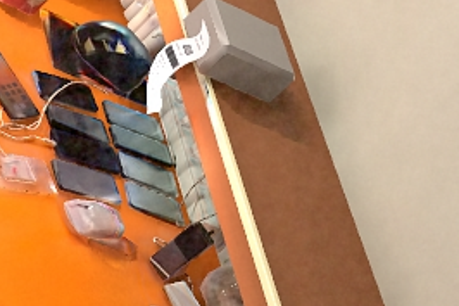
(1) Estimate the actual length of the label printer.
Solution: It's about 0.8 feet long.
